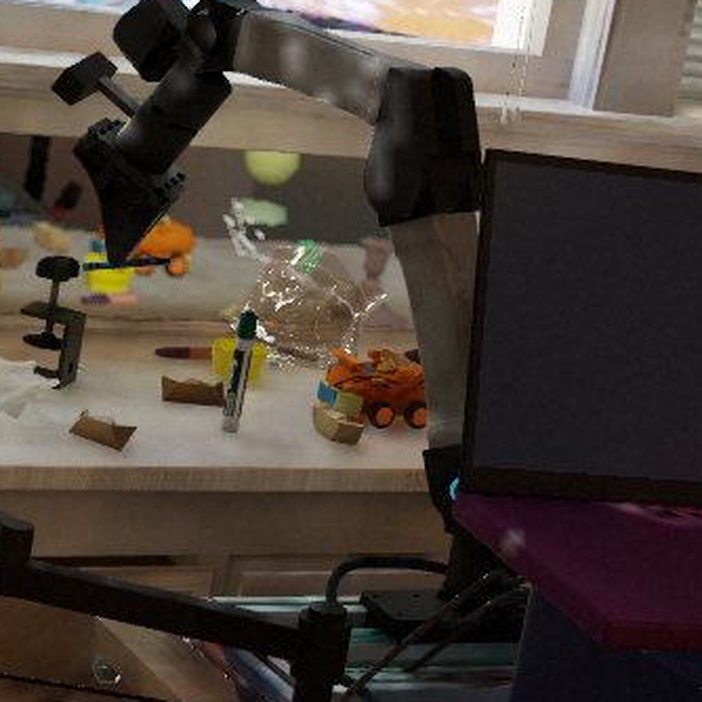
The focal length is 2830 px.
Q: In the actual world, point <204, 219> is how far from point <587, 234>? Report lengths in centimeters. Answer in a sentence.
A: The Euclidean distance from point <204, 219> to point <587, 234> measures 100cm.
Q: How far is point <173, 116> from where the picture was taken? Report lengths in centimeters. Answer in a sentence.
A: Measured from the camera, point <173, 116> is 257cm away.
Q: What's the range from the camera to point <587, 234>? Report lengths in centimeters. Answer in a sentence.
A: Judging by eye, point <587, 234> is 210cm from the camera.
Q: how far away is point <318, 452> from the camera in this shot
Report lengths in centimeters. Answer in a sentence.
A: Point <318, 452> is at a depth of 271cm.
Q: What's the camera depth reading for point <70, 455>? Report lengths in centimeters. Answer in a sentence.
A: From the lens, point <70, 455> is about 256cm away.
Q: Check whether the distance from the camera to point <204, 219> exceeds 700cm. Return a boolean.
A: false
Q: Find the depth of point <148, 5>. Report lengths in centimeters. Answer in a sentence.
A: The z-distance from the camera to point <148, 5> is 259cm.
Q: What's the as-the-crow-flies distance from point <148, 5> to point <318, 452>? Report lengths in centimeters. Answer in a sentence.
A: The vector from point <148, 5> to point <318, 452> has a length of 46cm.
